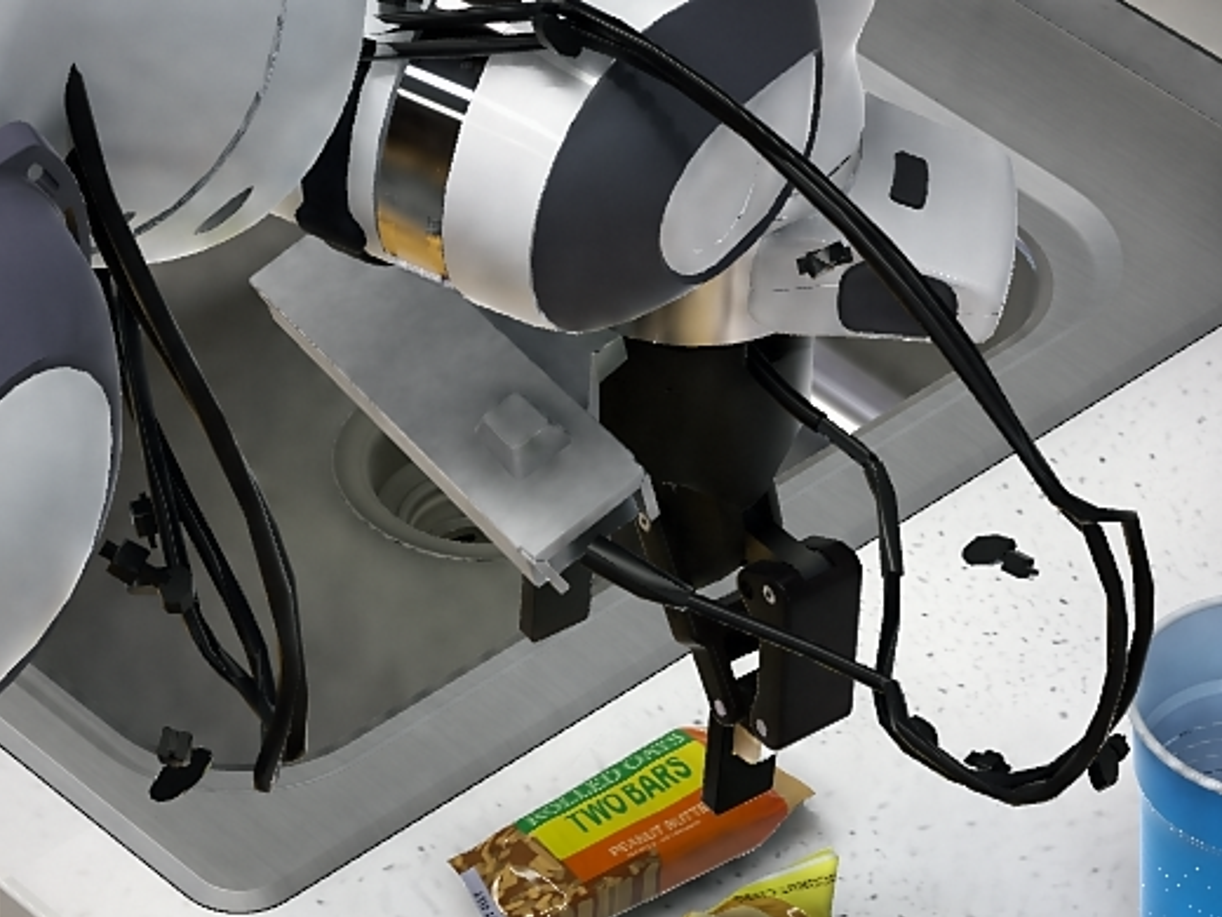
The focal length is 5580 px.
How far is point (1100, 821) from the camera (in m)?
1.80
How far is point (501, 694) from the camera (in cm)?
182.4
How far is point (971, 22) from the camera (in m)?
2.12
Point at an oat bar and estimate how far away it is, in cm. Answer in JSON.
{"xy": [520, 880], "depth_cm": 173.9}
